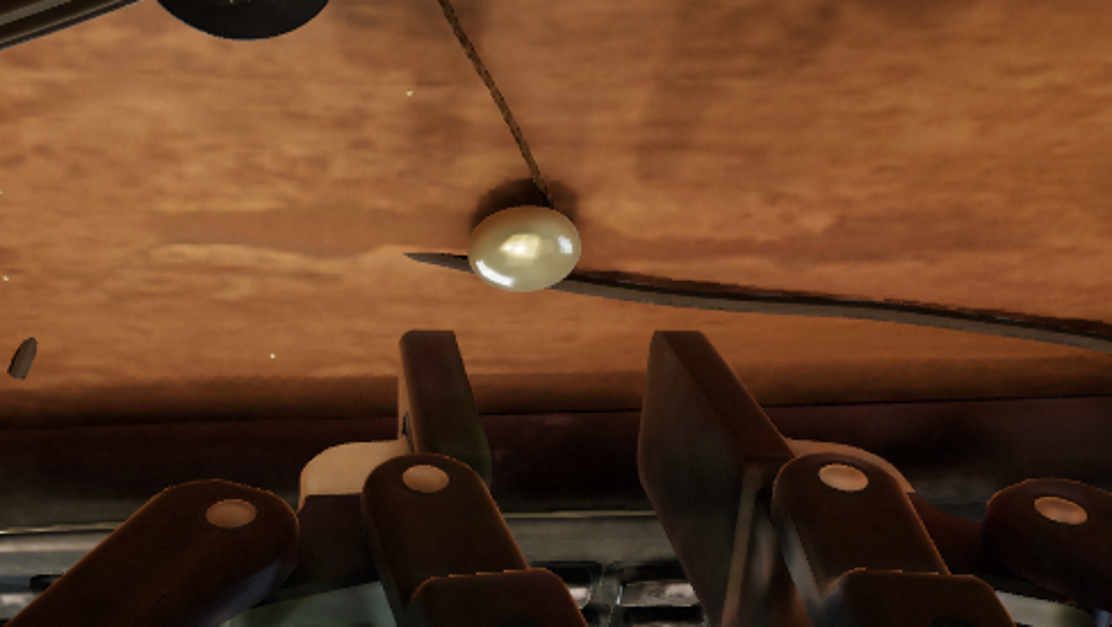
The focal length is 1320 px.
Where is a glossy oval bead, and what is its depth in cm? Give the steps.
Position in the image: (527, 251)
Opposite edges: (467, 248), (581, 248)
Span in pixels = 581 − 467 = 114 px
Physical span ≈ 1.7 cm
Depth = focal length × physical span ÷ span in pixels = 1320 × 1.7 ÷ 114 = 19.7 cm
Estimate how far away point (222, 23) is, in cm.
14.0
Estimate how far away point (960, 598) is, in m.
0.101
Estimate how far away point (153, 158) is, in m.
0.193
